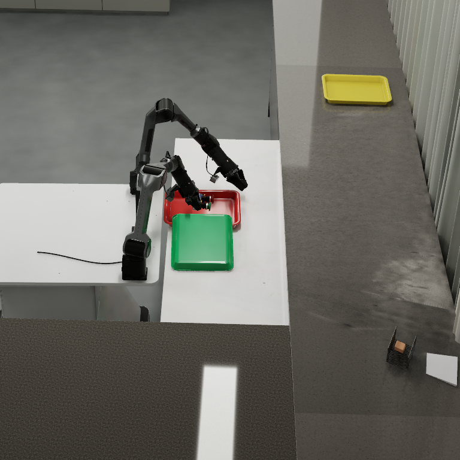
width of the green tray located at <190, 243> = 0.25 meters.
